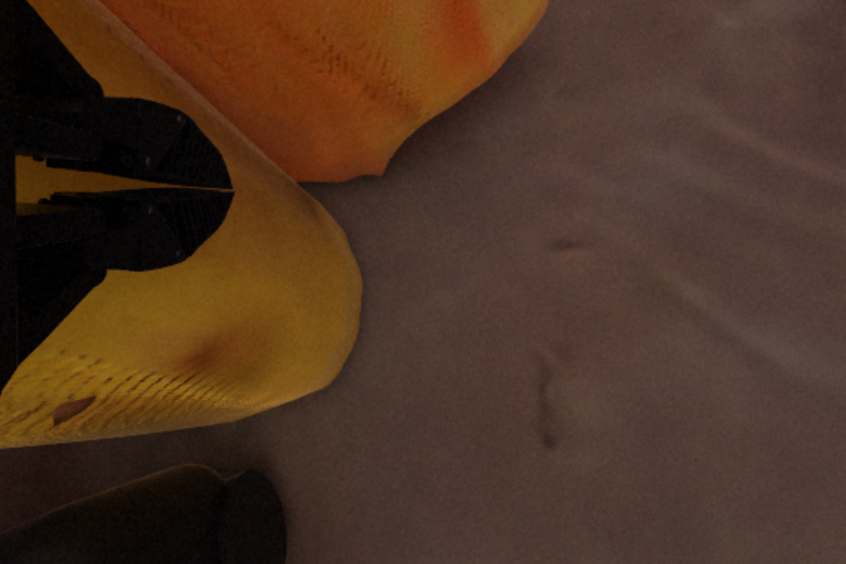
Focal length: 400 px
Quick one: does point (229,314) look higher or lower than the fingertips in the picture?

Lower

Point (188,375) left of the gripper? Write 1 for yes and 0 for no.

1

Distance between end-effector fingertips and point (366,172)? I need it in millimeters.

Approx. 360 millimetres

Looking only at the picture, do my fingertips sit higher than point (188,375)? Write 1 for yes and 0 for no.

1

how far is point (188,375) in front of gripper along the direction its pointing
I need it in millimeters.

Approx. 43 millimetres

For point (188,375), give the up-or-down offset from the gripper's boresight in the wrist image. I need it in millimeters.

Down: 107 millimetres

